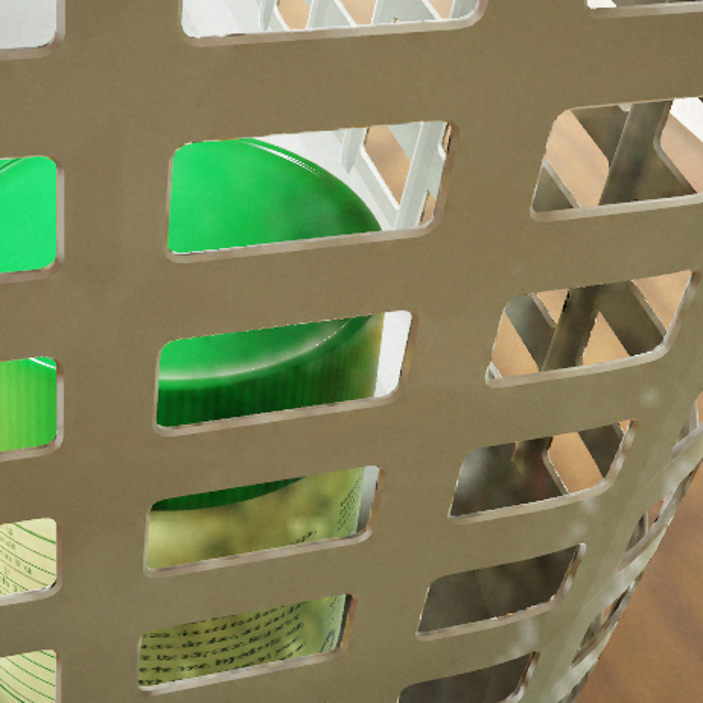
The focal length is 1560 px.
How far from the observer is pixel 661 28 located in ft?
0.447

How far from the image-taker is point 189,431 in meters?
0.154

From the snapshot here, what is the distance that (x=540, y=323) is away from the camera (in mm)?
289

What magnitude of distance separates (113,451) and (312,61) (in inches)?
1.83

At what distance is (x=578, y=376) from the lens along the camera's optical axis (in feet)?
0.549

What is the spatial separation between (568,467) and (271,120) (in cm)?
24.3

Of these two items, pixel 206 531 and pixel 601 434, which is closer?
pixel 206 531

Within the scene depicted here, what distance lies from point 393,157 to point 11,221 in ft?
0.800

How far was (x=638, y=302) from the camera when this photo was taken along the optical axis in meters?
0.256

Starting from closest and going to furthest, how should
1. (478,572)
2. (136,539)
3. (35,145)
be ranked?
1. (35,145)
2. (136,539)
3. (478,572)

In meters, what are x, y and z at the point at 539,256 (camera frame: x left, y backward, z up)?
(-0.018, -0.152, 0.009)

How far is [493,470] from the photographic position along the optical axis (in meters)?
0.308

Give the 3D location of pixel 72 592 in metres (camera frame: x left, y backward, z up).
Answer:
(0.030, -0.166, -0.026)

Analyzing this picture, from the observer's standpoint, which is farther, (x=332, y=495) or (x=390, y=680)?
(x=332, y=495)

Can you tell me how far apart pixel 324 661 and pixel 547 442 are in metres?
0.108

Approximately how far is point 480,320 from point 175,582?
0.045 m

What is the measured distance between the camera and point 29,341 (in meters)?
0.139

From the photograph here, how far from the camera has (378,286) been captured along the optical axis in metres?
0.148

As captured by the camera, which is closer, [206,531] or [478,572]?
[206,531]

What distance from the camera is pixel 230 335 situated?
0.692 feet

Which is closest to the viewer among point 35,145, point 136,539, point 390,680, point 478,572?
point 35,145

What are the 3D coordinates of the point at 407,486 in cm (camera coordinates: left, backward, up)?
(-0.6, -17.1, -1.5)

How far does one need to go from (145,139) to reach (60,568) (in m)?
0.055
